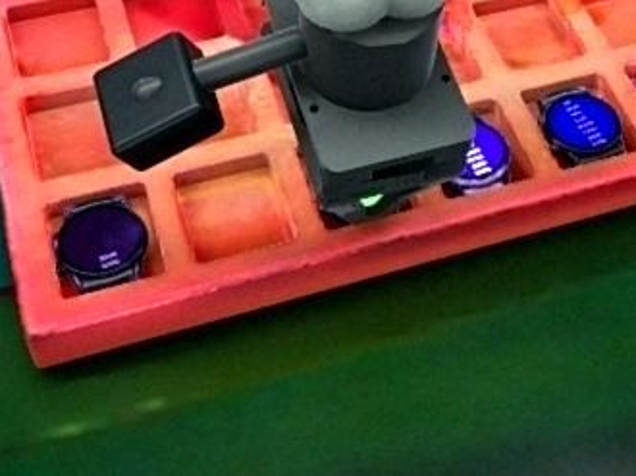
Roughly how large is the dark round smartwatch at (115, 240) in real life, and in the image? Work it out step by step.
True size ≈ 4.2 cm
Opposite edges: (55, 255), (148, 232)
Size in pixels = √((148 − 55)² + (255 − 232)²) = 96 px
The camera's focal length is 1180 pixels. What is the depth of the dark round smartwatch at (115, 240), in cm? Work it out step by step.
Depth = focal length × true size / size in pixels = 1180 × 4.2 / 96 = 51.6 cm
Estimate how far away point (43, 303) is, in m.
0.518
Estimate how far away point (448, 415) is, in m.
0.530
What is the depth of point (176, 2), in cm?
66.4
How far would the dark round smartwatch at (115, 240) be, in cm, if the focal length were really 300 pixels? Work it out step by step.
Depth = focal length × true size / size in pixels = 300 × 4.2 / 96 = 13.1 cm
